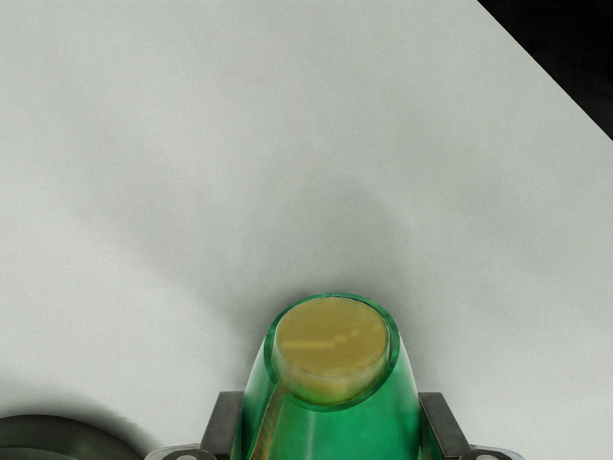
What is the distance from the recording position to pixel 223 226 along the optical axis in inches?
6.70

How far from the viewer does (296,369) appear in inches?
5.44

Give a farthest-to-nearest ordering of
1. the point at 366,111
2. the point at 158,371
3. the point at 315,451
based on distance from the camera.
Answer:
the point at 158,371 > the point at 366,111 > the point at 315,451

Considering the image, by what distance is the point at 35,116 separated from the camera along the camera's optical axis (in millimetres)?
160

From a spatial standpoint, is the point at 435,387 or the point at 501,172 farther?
the point at 435,387

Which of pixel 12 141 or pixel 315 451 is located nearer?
pixel 315 451

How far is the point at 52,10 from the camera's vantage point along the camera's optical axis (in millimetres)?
152

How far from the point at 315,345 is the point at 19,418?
100 millimetres

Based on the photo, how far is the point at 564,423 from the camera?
0.626ft

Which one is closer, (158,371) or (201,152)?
(201,152)

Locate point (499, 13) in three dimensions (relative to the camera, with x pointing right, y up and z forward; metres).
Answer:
(0.260, 0.292, 0.879)

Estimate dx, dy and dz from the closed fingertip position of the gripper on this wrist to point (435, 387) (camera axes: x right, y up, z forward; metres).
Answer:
(0.031, 0.007, 0.013)

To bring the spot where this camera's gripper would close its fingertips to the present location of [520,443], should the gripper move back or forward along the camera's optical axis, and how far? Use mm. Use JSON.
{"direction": "forward", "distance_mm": 19}

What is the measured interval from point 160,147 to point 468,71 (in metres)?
0.078

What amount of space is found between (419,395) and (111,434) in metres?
0.091

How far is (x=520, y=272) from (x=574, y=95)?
2.730 ft

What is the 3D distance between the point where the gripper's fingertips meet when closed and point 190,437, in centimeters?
4.5

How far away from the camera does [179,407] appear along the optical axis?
0.189 meters

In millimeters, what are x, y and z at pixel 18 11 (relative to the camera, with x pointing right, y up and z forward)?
(-67, 51, 152)

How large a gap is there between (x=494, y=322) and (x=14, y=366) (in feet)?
0.441

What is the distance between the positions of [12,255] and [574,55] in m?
0.887

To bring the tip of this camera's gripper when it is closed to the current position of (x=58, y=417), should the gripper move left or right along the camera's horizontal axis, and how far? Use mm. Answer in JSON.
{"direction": "left", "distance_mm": 78}

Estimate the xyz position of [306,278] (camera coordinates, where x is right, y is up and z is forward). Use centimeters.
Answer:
(0.0, -1.3, 17.5)

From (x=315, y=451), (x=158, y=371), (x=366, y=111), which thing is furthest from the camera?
(x=158, y=371)

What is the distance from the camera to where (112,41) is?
0.154 metres

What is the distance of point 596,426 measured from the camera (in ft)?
0.627

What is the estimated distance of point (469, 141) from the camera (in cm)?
16.3
